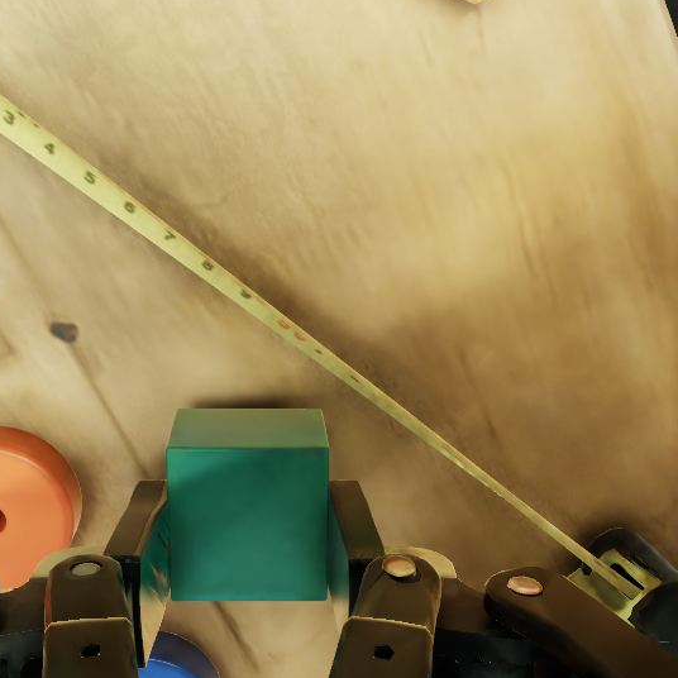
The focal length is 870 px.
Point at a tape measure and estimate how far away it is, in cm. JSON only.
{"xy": [644, 577], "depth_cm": 18.9}
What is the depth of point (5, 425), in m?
0.20
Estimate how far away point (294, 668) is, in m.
0.22
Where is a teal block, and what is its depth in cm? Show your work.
Location: (265, 550)
Endpoints: (247, 408), (247, 600)
Span in pixels = 600 − 408 = 192 px
Actual span ≈ 4.0 cm
Depth = focal length × actual span / span in pixels = 870 × 4.0 / 192 = 18.1 cm
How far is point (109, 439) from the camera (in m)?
0.20
